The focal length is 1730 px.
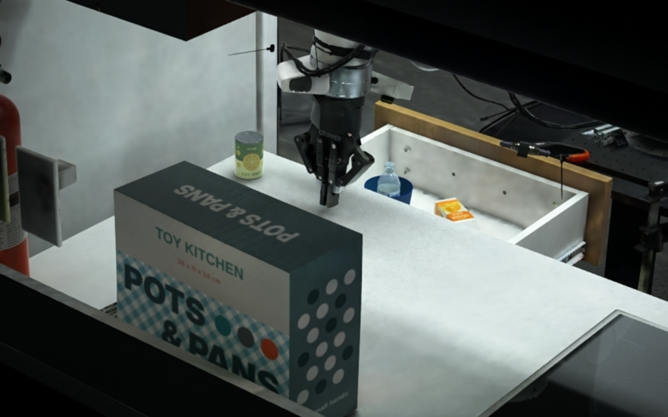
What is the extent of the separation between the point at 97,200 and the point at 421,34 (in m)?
1.067

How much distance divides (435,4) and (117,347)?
67.7cm

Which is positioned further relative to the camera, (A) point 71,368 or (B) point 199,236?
(A) point 71,368

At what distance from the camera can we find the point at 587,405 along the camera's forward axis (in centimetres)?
206.9

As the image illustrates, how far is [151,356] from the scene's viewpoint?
199.4 centimetres

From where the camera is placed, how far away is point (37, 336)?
83.57 inches

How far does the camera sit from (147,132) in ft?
8.517

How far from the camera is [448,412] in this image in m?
2.060

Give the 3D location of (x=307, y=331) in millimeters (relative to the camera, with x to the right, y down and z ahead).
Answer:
(-30, 137, 1932)

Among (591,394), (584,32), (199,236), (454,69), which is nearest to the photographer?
(584,32)

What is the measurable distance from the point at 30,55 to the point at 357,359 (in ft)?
2.179

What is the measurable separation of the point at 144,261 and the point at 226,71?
71.8 cm

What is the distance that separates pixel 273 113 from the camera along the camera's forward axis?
112.09 inches

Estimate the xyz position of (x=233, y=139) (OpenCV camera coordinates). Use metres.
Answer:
(-0.161, -0.110, 2.776)

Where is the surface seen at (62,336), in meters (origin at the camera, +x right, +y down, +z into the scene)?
(-0.328, 0.155, 2.090)

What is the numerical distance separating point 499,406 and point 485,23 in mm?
667

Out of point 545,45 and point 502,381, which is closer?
point 545,45

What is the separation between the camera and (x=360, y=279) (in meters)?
1.978

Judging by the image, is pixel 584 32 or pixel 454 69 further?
pixel 454 69

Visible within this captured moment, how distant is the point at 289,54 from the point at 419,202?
0.543 metres

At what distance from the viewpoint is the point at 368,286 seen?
2319mm

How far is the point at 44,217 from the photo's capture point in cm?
202.9

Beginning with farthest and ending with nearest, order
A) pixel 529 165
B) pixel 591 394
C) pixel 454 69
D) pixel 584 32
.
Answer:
pixel 529 165
pixel 591 394
pixel 454 69
pixel 584 32
